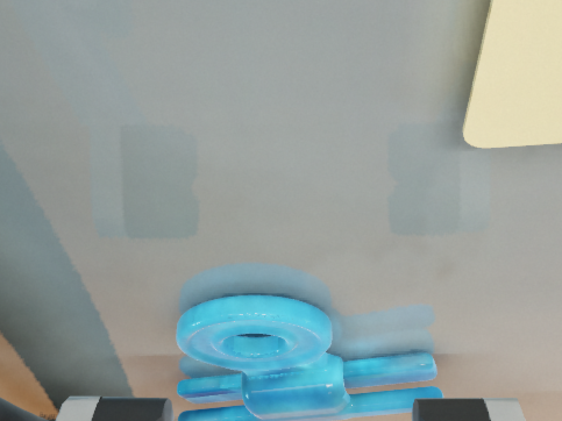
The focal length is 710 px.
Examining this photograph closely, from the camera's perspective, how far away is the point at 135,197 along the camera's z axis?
8.0 centimetres

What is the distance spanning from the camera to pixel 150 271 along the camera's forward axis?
3.80 inches

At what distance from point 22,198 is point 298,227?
3.1cm

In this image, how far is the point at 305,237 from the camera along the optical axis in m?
0.09

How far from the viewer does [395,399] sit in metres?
0.12

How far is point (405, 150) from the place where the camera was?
0.235 ft

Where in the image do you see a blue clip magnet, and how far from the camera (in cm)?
[305, 394], 12.0 cm

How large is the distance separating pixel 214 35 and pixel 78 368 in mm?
94

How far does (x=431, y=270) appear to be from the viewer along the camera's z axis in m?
0.10

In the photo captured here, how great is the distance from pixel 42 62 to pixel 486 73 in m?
0.04

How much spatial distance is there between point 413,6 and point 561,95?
0.01m

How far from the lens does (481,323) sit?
11.2 cm

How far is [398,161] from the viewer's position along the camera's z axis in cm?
7.3

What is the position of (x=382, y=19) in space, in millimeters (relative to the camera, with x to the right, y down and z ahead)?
(8, -15, 57)

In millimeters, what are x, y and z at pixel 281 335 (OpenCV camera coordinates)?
(0, 19, 104)
